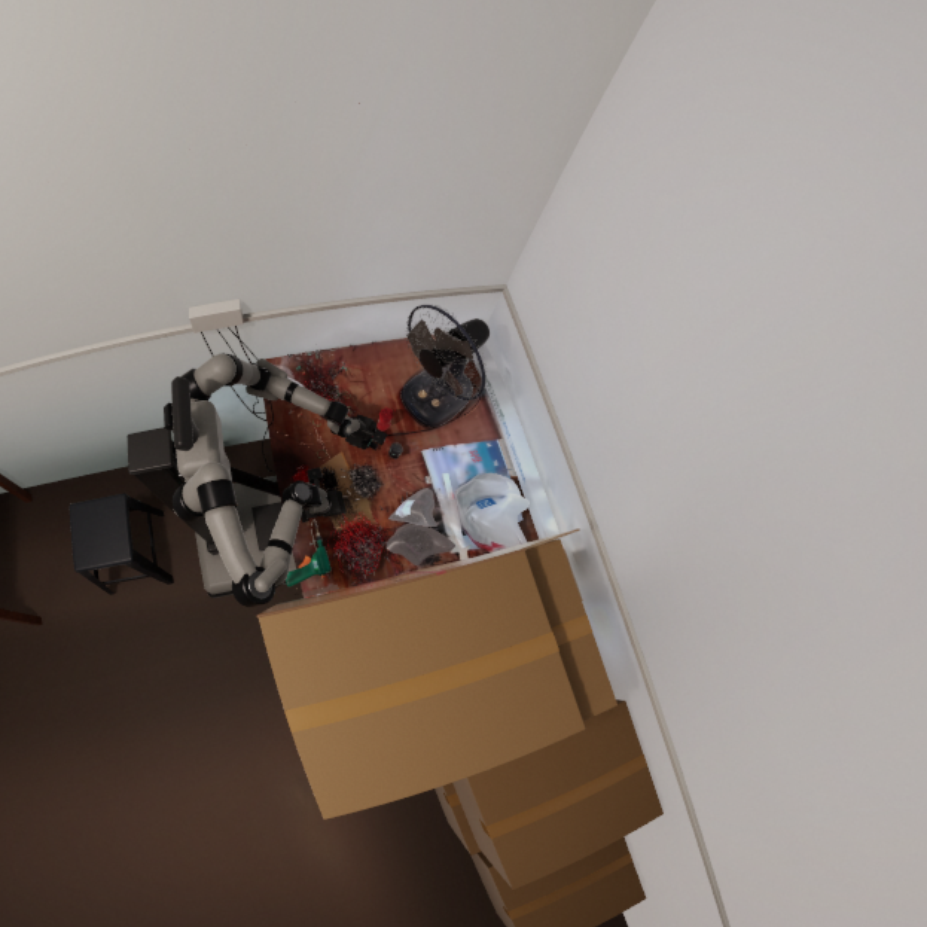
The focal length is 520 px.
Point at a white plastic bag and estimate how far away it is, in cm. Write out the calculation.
Pixel: (499, 496)
Edge pixels: (459, 520), (527, 501)
Span in the image = sqrt((527 - 459)^2 + (520 - 501)^2) = 71 px
Physical span ≈ 24.4 cm
Depth = focal length * physical span / span in the image = 520 * 24.4 / 71 = 178.7 cm
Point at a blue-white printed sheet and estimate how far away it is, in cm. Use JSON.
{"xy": [467, 460], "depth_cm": 189.3}
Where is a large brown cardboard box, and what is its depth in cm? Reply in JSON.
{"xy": [380, 683], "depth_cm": 104.2}
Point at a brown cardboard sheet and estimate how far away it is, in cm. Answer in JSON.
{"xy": [359, 506], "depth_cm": 170.1}
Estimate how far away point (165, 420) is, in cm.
99.9
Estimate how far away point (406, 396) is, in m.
1.88
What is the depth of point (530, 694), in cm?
113.3
